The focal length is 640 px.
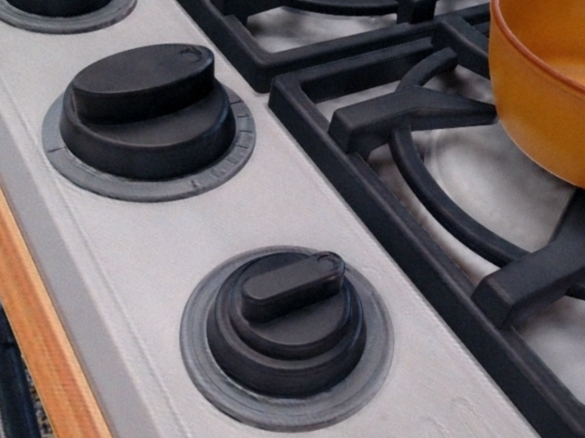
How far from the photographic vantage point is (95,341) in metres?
0.15

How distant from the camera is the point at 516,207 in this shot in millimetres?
176

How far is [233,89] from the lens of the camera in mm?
210

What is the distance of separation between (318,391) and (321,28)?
0.490 ft

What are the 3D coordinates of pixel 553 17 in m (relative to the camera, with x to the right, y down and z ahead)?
(0.081, -0.063, 0.194)

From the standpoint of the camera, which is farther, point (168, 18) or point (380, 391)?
point (168, 18)

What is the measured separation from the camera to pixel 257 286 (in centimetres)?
13.1

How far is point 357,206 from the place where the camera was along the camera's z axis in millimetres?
176

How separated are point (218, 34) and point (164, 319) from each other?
0.363 feet

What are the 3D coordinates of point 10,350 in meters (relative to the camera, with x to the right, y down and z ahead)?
(-0.090, 0.042, 0.216)

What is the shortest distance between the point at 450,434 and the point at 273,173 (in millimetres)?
88

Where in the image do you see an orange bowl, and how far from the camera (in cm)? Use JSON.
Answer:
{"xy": [583, 96], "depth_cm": 13.7}

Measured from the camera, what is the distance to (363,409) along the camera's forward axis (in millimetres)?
138

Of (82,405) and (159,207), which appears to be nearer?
(82,405)

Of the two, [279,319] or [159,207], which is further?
[159,207]

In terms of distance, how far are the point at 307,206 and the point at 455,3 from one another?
137 millimetres

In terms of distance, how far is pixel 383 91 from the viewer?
217mm

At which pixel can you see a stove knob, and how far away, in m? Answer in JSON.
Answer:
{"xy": [133, 131], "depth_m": 0.174}

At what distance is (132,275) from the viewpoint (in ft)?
0.52
